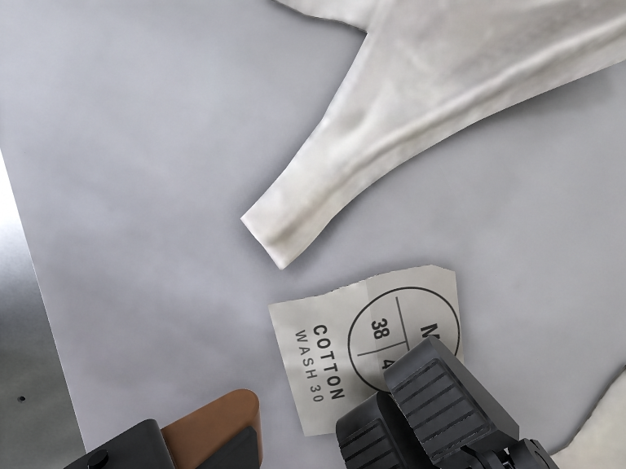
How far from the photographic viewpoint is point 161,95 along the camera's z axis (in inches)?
3.47

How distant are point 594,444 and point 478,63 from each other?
0.20 m

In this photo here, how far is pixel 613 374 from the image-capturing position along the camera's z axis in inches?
4.86

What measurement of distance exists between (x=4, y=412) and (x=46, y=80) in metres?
0.66

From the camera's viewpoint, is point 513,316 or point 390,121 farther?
point 513,316

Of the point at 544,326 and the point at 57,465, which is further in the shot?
the point at 57,465

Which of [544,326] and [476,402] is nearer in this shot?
[476,402]

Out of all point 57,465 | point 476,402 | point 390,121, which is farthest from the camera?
point 57,465

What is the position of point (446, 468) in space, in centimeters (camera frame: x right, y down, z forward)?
(4.0, 7.1, 7.0)

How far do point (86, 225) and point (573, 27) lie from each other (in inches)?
7.47

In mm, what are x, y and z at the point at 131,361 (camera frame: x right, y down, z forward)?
(-77, 54, 99)

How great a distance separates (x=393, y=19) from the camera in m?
0.09

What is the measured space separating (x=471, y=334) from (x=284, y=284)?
9.4cm

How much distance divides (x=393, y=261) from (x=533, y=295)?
0.242 feet

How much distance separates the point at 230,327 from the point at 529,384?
15.3 cm

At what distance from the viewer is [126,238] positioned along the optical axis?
0.306 ft

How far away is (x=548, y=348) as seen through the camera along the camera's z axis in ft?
0.39

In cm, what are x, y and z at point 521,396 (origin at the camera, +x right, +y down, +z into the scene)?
(10.7, 8.4, 12.0)

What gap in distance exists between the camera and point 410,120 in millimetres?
87

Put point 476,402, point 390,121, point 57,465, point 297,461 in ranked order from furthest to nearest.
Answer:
1. point 57,465
2. point 297,461
3. point 390,121
4. point 476,402

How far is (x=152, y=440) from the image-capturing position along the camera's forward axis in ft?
0.21

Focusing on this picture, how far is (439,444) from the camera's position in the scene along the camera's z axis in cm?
6.8

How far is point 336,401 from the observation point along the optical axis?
0.11 metres
